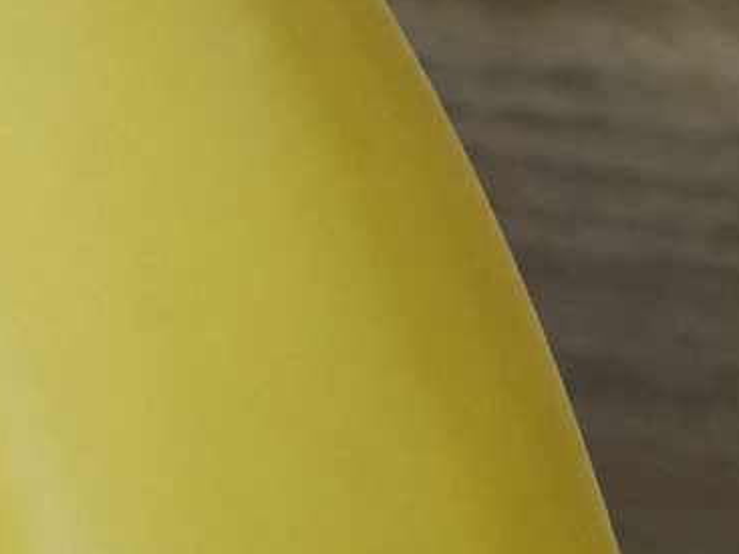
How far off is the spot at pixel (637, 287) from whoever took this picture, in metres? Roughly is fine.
The spot at pixel (637, 287) sits about 0.14 m away.
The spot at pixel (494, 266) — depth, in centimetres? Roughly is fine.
It's roughly 7 cm from the lens.
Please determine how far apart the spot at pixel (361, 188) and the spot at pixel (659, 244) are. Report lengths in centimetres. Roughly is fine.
They're about 8 cm apart.
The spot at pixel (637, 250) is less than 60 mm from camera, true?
no
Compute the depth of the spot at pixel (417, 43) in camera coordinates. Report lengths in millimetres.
The spot at pixel (417, 43) sits about 138 mm away.
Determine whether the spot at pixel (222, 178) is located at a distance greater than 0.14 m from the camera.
no
